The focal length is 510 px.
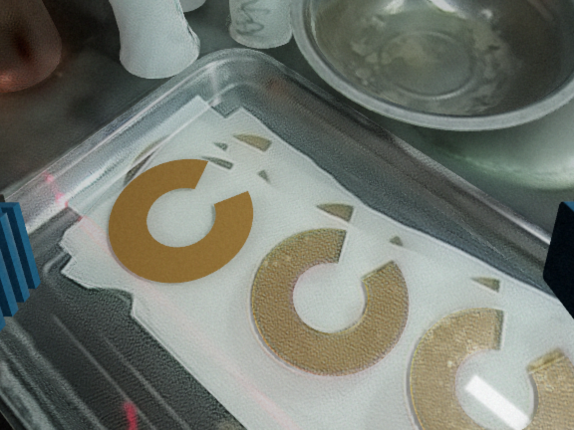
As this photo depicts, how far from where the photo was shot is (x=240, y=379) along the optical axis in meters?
0.262

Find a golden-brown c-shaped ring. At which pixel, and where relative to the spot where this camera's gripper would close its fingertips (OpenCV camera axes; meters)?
[278, 311], offset (-0.005, 0.048, 0.186)

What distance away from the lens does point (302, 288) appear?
28.6cm

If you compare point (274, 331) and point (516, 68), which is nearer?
point (274, 331)

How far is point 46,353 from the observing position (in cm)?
27.4

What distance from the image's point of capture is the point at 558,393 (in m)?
0.249

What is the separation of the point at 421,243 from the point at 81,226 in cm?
20.3

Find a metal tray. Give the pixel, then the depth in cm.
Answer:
[126, 377], 26.6 cm

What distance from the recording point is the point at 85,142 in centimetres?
31.5

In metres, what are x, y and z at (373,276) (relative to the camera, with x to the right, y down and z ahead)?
(0.048, 0.034, 0.285)

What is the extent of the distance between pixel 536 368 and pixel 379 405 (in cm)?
8.4

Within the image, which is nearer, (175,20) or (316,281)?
(316,281)

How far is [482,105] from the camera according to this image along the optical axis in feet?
1.143

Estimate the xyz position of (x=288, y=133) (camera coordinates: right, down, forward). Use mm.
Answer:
(1, -55, 345)

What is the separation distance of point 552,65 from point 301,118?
0.176m

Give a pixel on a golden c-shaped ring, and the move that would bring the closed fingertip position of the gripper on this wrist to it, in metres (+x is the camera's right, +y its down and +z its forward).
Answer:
(152, 266), offset (-0.076, 0.025, 0.202)

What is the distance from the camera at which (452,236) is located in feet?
0.982

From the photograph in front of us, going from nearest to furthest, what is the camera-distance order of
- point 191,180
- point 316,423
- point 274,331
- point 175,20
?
point 316,423, point 274,331, point 191,180, point 175,20

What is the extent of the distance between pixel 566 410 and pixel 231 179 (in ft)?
0.732

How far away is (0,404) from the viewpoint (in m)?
0.239
